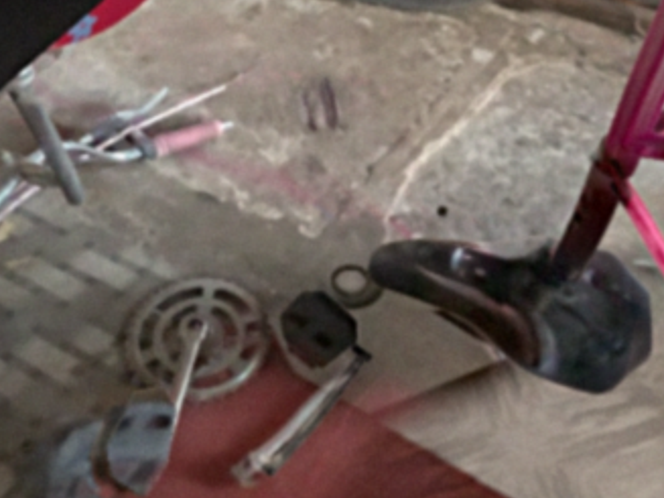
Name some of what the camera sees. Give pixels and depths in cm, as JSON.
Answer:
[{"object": "bicycle crankset", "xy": [143, 423], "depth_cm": 48.0}, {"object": "bicycle crank", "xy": [323, 326], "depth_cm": 57.6}]

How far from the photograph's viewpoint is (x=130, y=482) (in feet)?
1.50

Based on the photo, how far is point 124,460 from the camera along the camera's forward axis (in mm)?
468

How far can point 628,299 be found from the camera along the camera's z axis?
528mm

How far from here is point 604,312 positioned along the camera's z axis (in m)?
0.51

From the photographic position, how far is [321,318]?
583mm

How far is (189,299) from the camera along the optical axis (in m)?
0.63

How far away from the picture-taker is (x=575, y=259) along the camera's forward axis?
1.582 ft
